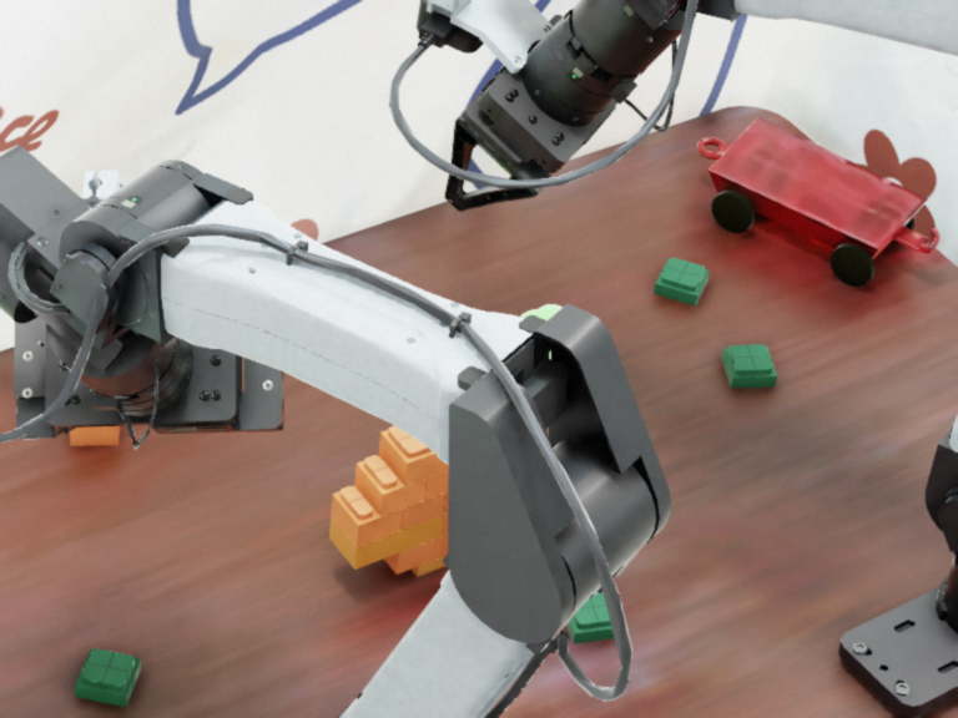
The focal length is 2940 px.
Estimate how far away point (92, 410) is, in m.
1.554
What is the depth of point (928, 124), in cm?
215.9
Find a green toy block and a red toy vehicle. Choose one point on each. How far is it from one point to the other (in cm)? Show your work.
Green toy block: at (101, 683), depth ~ 172.8 cm
Red toy vehicle: at (828, 197), depth ~ 210.5 cm
Gap across the image ~ 56.4 cm
Depth gap = 210.5 - 172.8 = 37.7 cm
Distance = sqrt(gap across the image**2 + depth gap**2) = sqrt(56.4**2 + 37.7**2) = 67.8 cm
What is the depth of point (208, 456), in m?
1.903
